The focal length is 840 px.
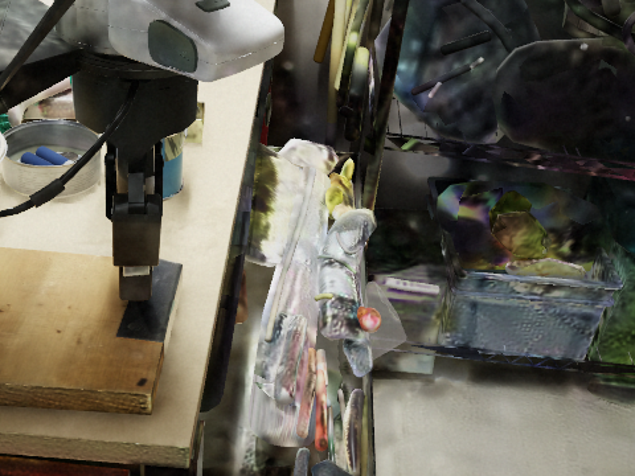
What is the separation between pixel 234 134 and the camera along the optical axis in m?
0.859

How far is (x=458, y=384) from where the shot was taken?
1941mm

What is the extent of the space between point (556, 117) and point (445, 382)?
702mm

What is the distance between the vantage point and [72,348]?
1.781ft

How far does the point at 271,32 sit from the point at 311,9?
1.548 metres

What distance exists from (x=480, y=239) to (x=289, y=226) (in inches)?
37.49

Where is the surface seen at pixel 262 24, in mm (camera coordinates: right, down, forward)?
(-30, -115, 455)

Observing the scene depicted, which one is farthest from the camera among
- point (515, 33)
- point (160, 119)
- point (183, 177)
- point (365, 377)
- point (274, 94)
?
point (274, 94)

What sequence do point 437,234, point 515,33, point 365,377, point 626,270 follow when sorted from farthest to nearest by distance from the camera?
point 437,234 → point 626,270 → point 515,33 → point 365,377

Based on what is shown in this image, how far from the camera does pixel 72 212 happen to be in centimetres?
71.1

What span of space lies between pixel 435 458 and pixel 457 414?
0.145 metres

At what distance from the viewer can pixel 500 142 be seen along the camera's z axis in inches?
83.65

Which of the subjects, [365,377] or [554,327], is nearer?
[365,377]

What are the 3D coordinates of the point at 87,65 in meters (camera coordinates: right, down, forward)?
(-0.126, -0.095, 0.463)

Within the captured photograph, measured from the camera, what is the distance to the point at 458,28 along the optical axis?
1.573 metres

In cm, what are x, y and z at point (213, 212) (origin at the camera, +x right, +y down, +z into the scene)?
(-9.0, -2.2, 73.4)

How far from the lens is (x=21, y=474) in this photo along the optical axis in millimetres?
523

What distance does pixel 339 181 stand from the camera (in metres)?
1.098

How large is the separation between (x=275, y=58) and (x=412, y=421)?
899mm

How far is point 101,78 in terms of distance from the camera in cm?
47.2

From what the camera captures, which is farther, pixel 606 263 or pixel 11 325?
pixel 606 263

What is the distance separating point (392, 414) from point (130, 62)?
147.6 cm

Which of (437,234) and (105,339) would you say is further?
(437,234)
